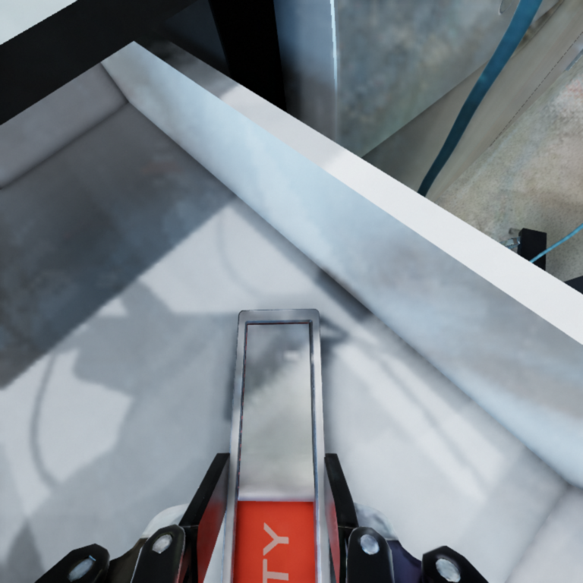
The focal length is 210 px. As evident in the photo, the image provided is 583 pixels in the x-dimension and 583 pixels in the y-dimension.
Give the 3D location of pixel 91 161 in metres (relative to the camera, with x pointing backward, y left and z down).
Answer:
(-0.219, 0.204, -0.133)

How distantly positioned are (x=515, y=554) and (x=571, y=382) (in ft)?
0.352

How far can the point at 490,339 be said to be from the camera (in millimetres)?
74

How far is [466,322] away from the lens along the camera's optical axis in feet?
0.253

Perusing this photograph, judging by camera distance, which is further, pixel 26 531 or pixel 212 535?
pixel 26 531

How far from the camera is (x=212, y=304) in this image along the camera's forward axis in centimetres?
15.6

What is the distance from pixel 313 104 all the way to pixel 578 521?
9.34 inches

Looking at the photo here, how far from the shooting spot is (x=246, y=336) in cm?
12.4

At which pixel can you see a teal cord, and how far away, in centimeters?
[524,19], 9.6 centimeters

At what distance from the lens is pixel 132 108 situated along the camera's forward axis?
0.239 meters

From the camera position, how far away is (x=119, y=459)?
0.430 ft

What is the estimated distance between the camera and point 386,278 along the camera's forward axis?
0.321ft

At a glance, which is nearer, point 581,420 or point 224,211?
point 581,420

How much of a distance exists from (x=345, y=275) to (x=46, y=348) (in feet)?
0.731

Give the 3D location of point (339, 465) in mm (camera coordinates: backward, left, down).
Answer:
(-97, -22, 79)

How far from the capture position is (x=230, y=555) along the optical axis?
0.093 metres

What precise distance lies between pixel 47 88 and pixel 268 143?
0.076 m

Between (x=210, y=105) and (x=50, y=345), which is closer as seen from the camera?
(x=210, y=105)
